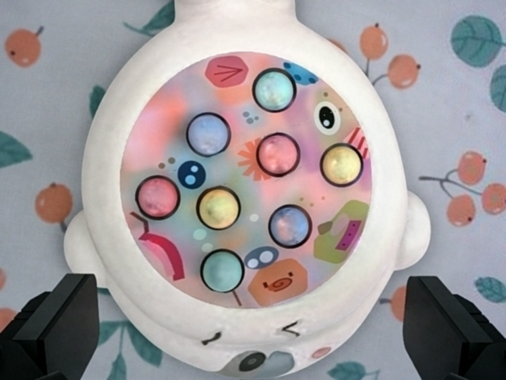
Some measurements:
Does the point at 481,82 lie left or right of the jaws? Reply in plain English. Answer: Looks like right.
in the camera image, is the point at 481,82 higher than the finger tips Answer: Yes.
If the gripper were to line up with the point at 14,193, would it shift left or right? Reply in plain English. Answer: Confirmed: left.
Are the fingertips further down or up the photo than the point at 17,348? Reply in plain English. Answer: In the photo, the fingertips appear further up.
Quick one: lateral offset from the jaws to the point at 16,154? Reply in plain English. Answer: That's 0.152m to the left.
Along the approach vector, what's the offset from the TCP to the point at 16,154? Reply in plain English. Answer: Estimated 0.199m.
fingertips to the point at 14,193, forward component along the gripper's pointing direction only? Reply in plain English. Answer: Around 0.194m forward.
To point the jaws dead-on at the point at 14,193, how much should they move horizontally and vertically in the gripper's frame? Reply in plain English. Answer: It's 0.154m to the left and 0.020m down in the gripper's frame.
